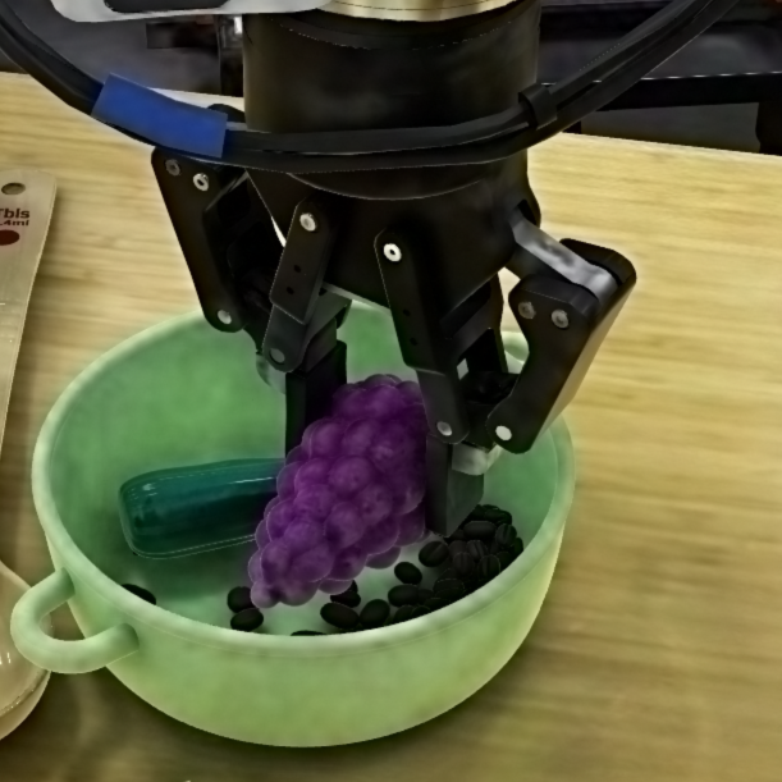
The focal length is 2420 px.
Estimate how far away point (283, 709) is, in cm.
65.2
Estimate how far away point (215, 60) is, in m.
1.04
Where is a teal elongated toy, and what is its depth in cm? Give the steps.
Position in the image: (150, 521)
Edge pixels: (199, 464), (211, 550)
Size in pixels = sqrt((211 - 199)^2 + (550 - 464)^2) = 87 px
Real size ≈ 2.6 cm
Depth = focal length * real size / size in pixels = 2420 * 2.6 / 87 = 72.3 cm
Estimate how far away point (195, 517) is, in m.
0.72
